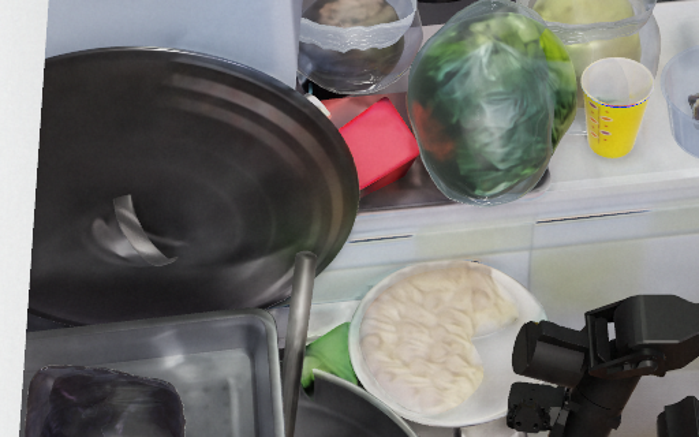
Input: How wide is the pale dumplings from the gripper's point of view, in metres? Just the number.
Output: 0.16
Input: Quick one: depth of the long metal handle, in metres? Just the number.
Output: 1.76
